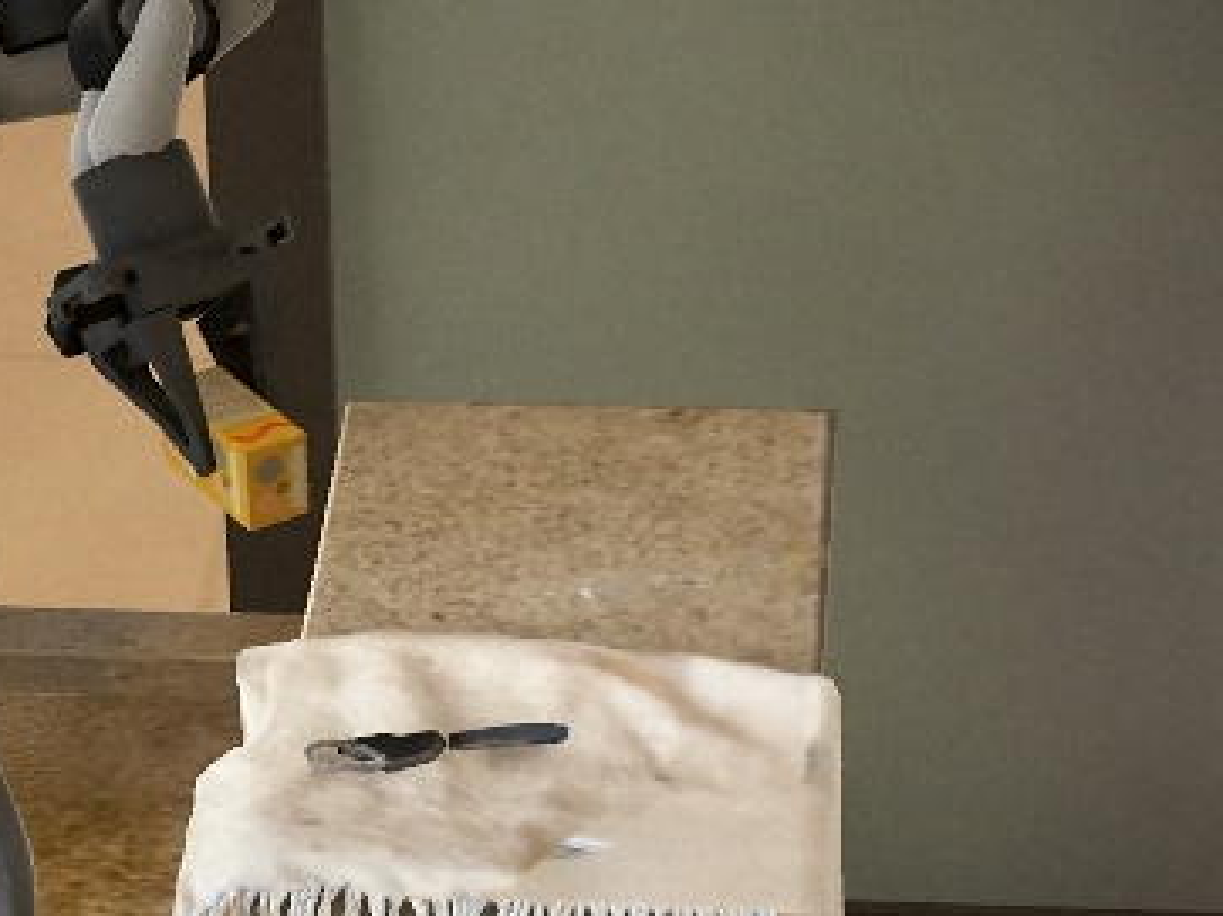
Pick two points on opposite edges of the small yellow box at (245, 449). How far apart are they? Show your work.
Real size ≈ 5.1 cm
Endpoints: (209, 496), (276, 411)
Size in pixels = √((276 - 209)² + (496 - 411)²) = 108 px
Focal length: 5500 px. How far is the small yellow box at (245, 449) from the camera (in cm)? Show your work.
Distance from the camera = focal length × real size / size in pixels = 5500 × 5.1 / 108 = 259.7 cm
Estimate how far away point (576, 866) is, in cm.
227.3
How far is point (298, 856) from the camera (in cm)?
227.4
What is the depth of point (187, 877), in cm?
229.9
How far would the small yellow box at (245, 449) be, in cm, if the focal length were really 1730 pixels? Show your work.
Distance from the camera = focal length × real size / size in pixels = 1730 × 5.1 / 108 = 81.7 cm
